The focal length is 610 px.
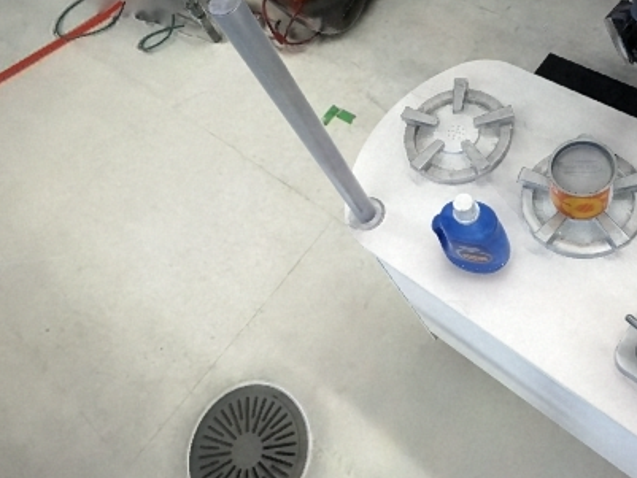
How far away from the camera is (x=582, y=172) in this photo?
0.580 m

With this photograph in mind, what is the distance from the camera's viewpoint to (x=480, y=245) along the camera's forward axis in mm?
581

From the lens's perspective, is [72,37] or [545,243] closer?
[545,243]

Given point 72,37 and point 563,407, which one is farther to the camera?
point 72,37

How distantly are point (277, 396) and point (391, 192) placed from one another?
573mm

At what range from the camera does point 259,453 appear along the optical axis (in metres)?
1.130

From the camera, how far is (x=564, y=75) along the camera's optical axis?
111.4 cm

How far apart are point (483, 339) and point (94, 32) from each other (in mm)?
1524

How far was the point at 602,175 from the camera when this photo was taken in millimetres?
571

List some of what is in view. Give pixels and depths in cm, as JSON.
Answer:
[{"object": "blue bottle", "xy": [472, 251], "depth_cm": 59.9}]

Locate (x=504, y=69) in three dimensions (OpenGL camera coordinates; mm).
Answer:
(236, 216, -744)

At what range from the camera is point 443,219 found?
582 millimetres

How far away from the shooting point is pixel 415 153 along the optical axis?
727 mm

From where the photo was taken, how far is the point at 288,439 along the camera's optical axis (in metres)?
1.121

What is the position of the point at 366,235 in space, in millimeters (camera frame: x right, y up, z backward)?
(57, 4, -718)

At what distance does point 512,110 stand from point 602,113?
106 mm

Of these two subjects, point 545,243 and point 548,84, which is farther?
point 548,84

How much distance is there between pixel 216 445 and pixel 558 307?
2.506ft
